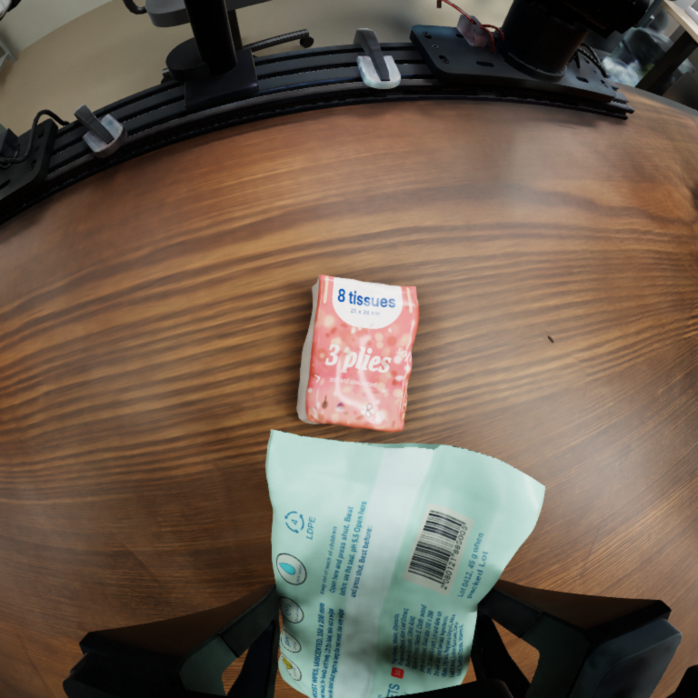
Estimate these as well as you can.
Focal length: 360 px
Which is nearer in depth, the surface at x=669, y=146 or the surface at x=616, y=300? The surface at x=616, y=300
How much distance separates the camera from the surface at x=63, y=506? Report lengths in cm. About 17.2 cm
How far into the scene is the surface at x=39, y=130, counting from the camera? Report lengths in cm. About 17.5 cm
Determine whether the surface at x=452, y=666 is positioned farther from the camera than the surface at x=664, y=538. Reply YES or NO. NO
